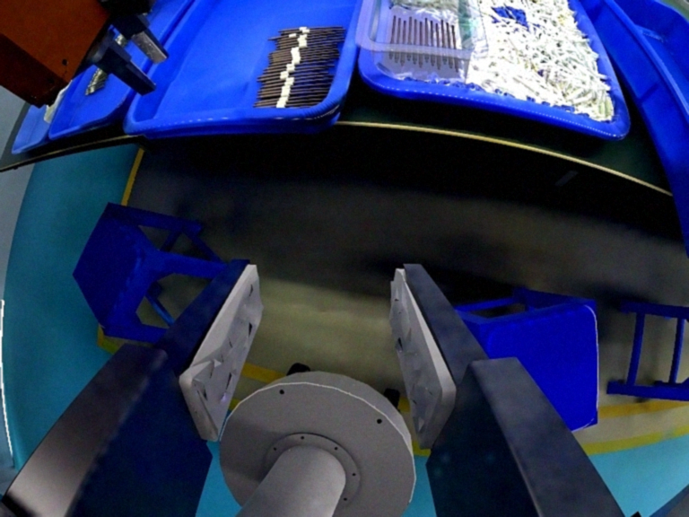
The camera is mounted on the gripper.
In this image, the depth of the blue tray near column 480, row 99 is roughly 232 mm.
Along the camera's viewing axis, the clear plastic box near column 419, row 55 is 211 mm out.
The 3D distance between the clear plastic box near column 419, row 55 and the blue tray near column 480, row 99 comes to 70 mm.
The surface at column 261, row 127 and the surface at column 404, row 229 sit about 810 mm from each other.
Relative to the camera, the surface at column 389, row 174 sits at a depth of 1082 mm.
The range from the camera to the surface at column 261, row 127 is 286 mm.
